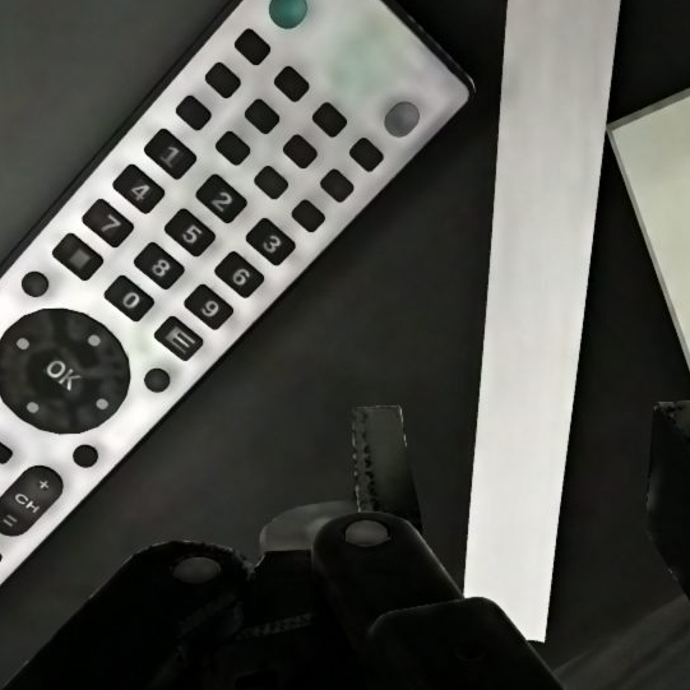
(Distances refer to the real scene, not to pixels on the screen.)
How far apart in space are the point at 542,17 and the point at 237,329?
0.093m

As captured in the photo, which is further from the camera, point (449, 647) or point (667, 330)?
point (667, 330)

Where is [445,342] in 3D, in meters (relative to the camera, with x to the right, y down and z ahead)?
(0.024, -0.001, 0.280)

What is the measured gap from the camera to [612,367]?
285mm

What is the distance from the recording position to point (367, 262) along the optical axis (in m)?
0.271

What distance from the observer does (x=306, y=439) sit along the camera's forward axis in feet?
0.942

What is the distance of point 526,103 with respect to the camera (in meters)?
0.254

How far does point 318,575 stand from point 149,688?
0.026 metres

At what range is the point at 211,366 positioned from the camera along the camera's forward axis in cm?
25.6

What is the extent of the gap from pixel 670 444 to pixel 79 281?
0.442ft

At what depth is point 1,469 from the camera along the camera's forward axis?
0.262 m

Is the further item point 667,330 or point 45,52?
point 667,330

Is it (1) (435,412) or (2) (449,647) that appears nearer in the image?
(2) (449,647)

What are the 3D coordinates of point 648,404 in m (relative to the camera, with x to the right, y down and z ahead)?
(0.076, 0.015, 0.289)

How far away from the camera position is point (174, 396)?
0.845 feet

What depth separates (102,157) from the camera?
23.7cm

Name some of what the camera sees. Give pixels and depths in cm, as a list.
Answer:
- long white strip (535, 207): 26.2 cm

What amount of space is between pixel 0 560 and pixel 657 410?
0.167m
